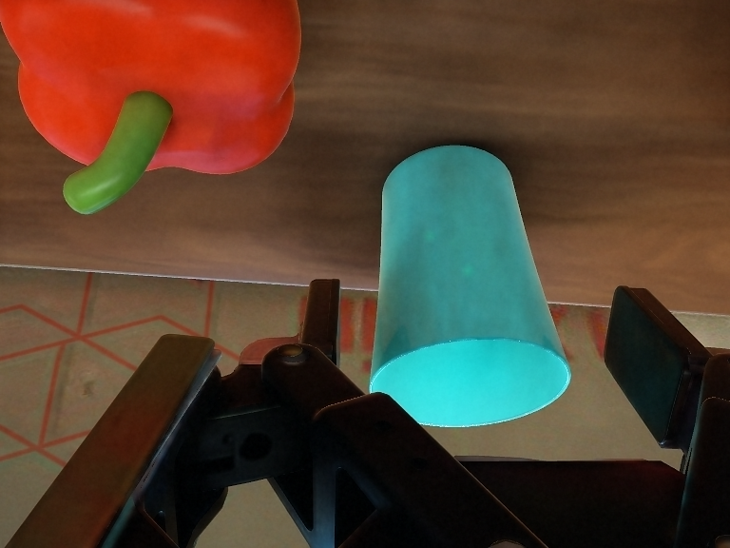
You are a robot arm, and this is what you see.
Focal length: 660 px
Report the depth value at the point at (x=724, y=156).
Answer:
roughly 19.1 centimetres
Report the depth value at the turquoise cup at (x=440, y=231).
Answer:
roughly 16.6 centimetres
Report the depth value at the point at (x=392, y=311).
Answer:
roughly 16.1 centimetres
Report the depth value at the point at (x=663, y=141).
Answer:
roughly 18.6 centimetres
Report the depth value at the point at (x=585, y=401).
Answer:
roughly 26.7 centimetres
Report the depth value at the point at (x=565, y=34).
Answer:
roughly 15.7 centimetres
